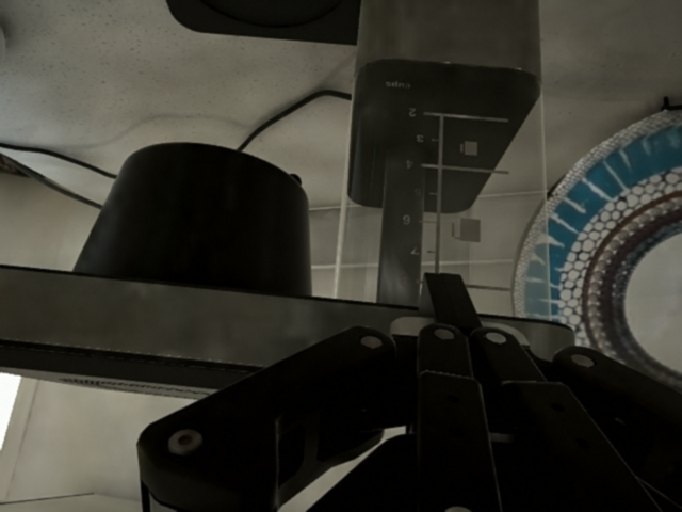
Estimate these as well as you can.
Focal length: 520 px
Answer this for the image: pixel x=556, y=413 closer to the camera than pixel x=441, y=500? (Y/N)
Answer:
N
How far back from the lens is pixel x=439, y=115? Tell me briefly.
Answer:
The distance between the lens and pixel x=439, y=115 is 8.9 inches.
how far apart pixel x=504, y=4 and pixel x=48, y=267
Tell me briefly.
Answer:
The vector from pixel x=504, y=4 to pixel x=48, y=267 has a length of 44.0 inches.
Pixel x=48, y=267 vs pixel x=128, y=13: is the first one nearer the camera? (Y/N)
Answer:
N
Could you tell me how far apart pixel x=424, y=22 and pixel x=441, y=500 really are? Tell me briefly.
Answer:
As the crow flies, pixel x=424, y=22 to pixel x=441, y=500 is 8.8 inches.
In this photo, does pixel x=504, y=4 lie less than 20 inches from the point the shot was taken from? (Y/N)
Answer:
Y
How far from the camera would you say pixel x=424, y=22 is? Tell me briefly.
Answer:
In this image, the depth of pixel x=424, y=22 is roughly 9.6 inches.
how far is it pixel x=439, y=115 to pixel x=128, y=13
Tell me briefly.
Answer:
The direct distance between pixel x=439, y=115 and pixel x=128, y=13 works out to 15.6 inches.
